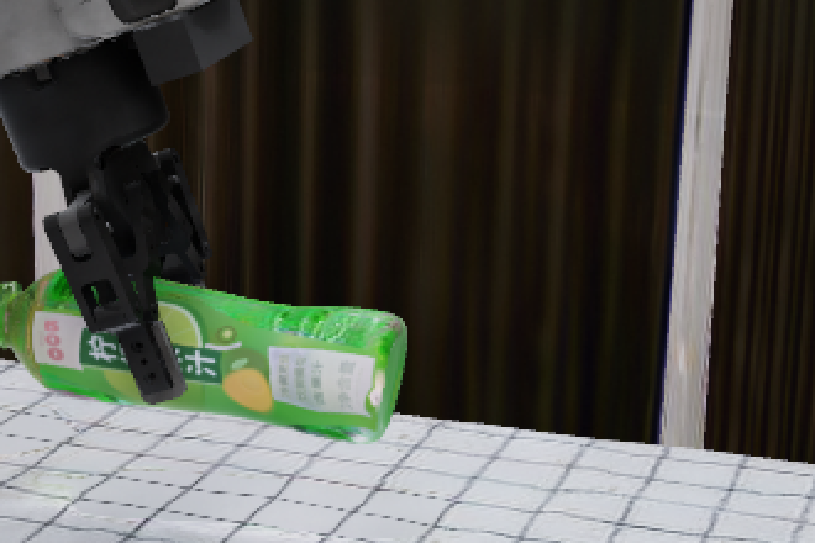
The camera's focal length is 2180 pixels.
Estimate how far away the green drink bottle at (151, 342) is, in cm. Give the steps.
Real size ~ 19.4 cm
Endpoints: (5, 318), (399, 383)
Apparent size = sqrt((399 - 5)**2 + (383 - 318)**2) = 399 px
Depth = focal length * real size / apparent size = 2180 * 19.4 / 399 = 106.0 cm
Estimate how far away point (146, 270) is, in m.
1.028
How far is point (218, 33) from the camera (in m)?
1.021
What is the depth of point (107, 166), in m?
1.023
